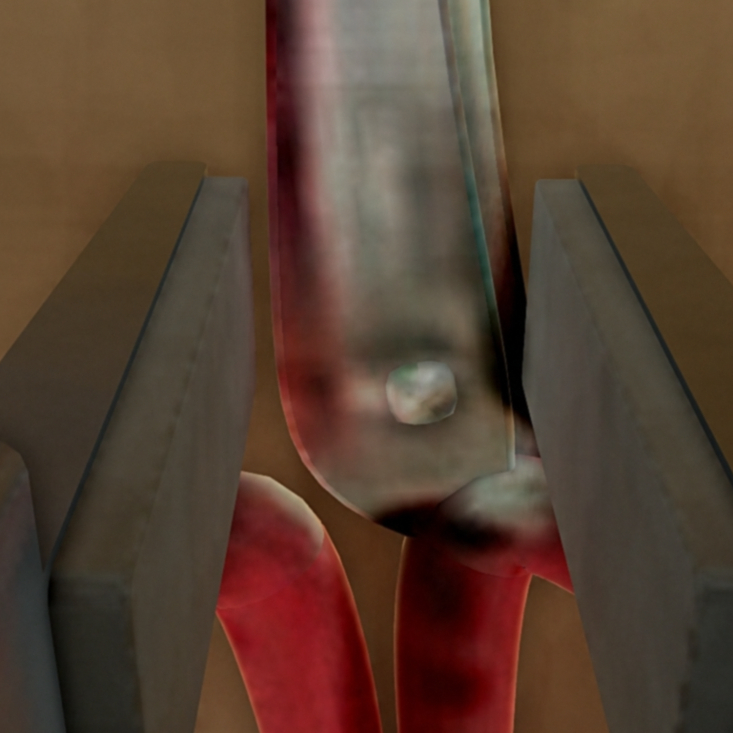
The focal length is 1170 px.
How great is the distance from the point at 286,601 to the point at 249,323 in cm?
2.6

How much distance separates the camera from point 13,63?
0.436 feet

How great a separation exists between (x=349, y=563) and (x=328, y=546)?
0.045 metres

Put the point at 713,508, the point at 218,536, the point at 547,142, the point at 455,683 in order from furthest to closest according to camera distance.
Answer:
the point at 547,142 → the point at 455,683 → the point at 218,536 → the point at 713,508

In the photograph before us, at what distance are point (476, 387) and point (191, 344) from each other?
38 millimetres

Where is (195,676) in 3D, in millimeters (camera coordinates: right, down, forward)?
(-9, 16, 61)

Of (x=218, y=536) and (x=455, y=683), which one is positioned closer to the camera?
(x=218, y=536)

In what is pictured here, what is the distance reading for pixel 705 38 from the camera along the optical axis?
0.437 feet

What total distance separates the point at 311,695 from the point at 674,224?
5.4 centimetres

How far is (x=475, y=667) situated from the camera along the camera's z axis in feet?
0.340

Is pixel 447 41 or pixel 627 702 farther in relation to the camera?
pixel 447 41

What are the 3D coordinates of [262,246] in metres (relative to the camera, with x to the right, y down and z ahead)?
(-0.012, -0.014, 0.138)

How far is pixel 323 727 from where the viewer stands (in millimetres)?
106

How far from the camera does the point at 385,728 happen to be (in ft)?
0.493

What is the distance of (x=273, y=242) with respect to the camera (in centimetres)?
8.8

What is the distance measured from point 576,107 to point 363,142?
58 mm

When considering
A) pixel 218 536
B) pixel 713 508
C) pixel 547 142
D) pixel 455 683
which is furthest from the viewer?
pixel 547 142

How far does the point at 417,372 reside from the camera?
0.302ft

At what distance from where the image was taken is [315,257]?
88 millimetres

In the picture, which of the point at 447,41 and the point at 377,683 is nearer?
the point at 447,41

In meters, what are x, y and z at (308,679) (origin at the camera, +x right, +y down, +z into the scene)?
(-0.005, 0.027, 0.103)

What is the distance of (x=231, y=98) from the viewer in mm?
134
